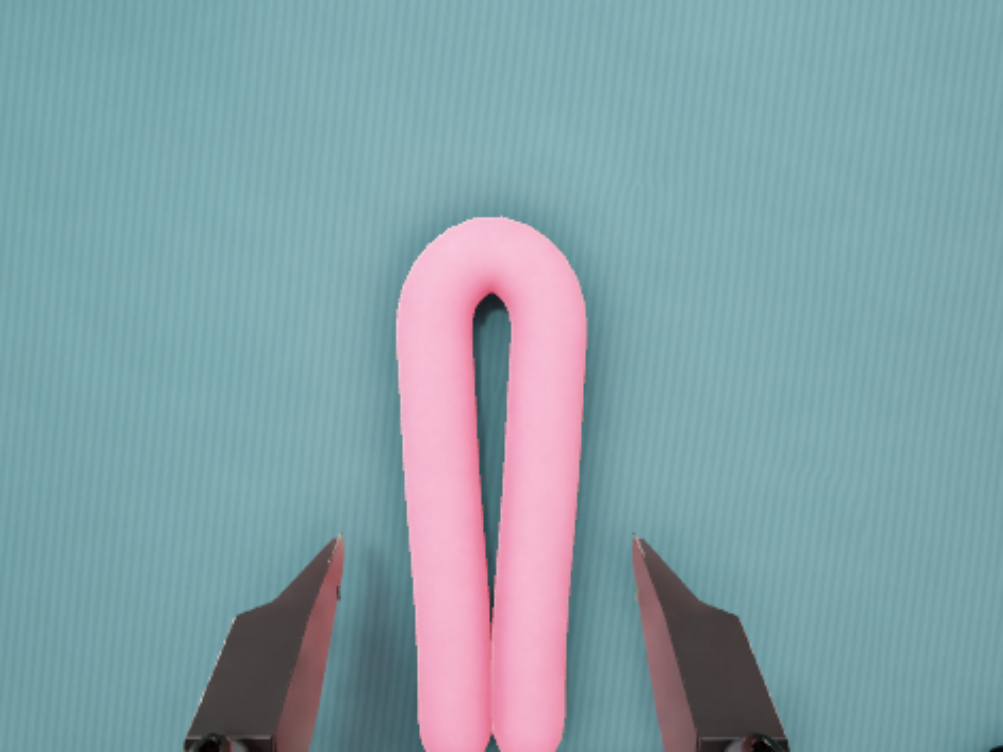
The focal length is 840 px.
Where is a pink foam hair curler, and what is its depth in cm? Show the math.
Location: (448, 290)
Edge pixels: (490, 217), (490, 732)
Apparent span = 732 − 217 = 515 px
Actual span ≈ 11.5 cm
Depth = focal length × actual span / apparent span = 840 × 11.5 / 515 = 18.8 cm
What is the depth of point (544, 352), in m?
0.179
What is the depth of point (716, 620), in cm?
13.9
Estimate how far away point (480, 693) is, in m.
0.185
